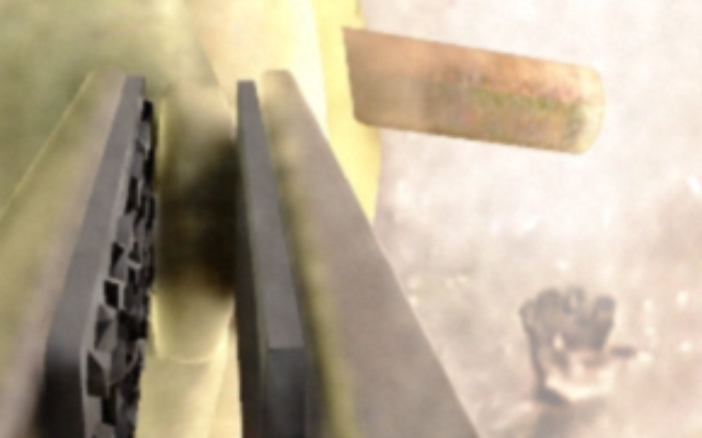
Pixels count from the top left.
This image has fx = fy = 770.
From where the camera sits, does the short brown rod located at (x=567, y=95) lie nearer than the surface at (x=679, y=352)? yes
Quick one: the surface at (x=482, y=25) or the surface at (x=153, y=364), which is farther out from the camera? the surface at (x=482, y=25)
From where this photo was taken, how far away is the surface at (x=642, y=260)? about 109.3 centimetres
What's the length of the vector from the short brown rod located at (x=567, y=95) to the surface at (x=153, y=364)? about 13.7 centimetres
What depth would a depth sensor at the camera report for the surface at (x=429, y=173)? about 104.3 centimetres
